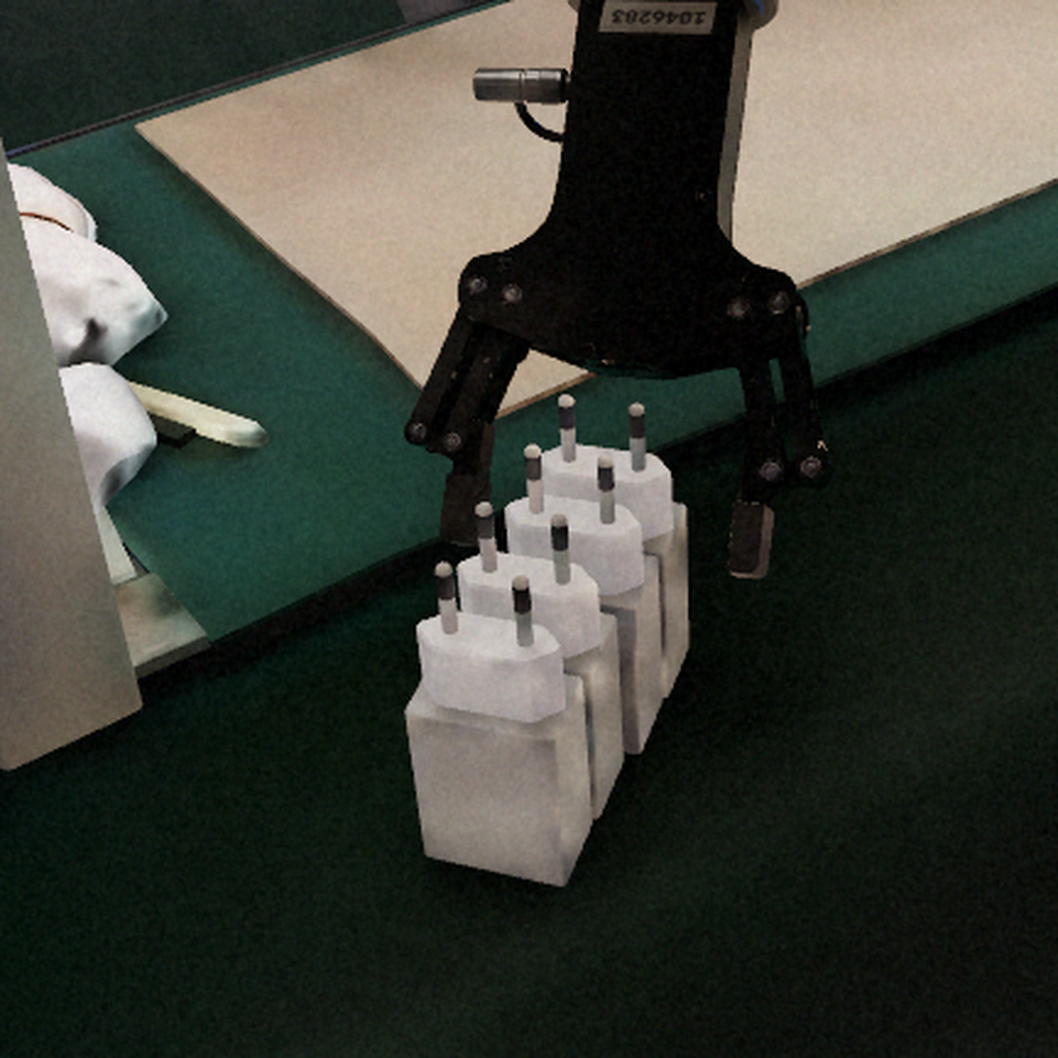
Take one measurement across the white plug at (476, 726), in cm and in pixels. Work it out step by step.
Physical size ≈ 4.2 cm
Opposite edges: (407, 731), (584, 719)
Apparent size = √((584 − 407)² + (731 − 719)²) = 177 px
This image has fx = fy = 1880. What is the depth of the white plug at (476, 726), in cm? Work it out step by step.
Depth = focal length × physical size ÷ apparent size = 1880 × 4.2 ÷ 177 = 44.6 cm
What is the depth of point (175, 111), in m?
0.820
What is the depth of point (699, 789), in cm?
47.5
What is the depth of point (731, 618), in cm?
52.6
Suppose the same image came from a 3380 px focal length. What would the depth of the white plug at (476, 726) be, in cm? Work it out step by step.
Depth = focal length × physical size ÷ apparent size = 3380 × 4.2 ÷ 177 = 80.2 cm
